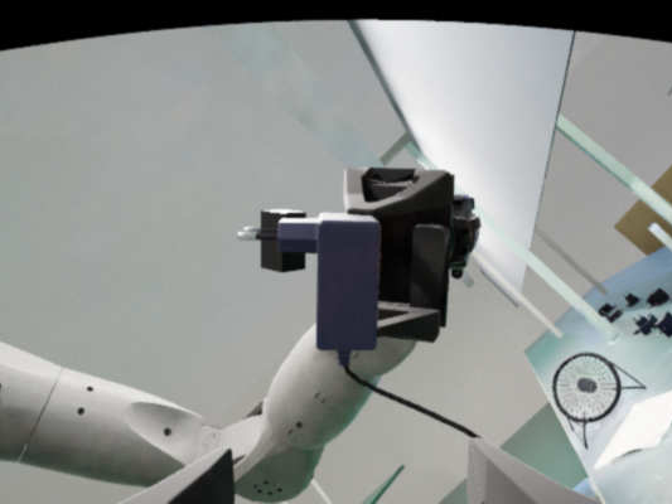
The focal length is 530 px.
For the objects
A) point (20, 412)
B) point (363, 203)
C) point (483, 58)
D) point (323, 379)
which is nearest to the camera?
point (363, 203)

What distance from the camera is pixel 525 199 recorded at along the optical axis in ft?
4.433

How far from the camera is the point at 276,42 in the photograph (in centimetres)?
120.0

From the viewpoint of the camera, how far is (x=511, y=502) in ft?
0.284

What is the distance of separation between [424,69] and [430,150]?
0.872 metres

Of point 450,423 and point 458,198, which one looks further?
point 458,198

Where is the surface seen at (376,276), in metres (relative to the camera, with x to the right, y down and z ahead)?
(0.018, 0.011, 0.240)

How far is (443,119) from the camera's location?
1.376 meters

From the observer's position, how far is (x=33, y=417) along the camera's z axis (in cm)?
60.8

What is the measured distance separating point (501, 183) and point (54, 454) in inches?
46.84

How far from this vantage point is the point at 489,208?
6.413ft

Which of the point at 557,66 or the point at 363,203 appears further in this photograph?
the point at 557,66

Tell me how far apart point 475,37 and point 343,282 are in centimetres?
64.5

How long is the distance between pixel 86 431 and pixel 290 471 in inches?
9.60

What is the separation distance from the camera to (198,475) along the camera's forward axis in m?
0.100

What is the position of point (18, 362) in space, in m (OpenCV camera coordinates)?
(-0.364, 0.127, 0.632)

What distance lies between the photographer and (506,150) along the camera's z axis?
3.672ft
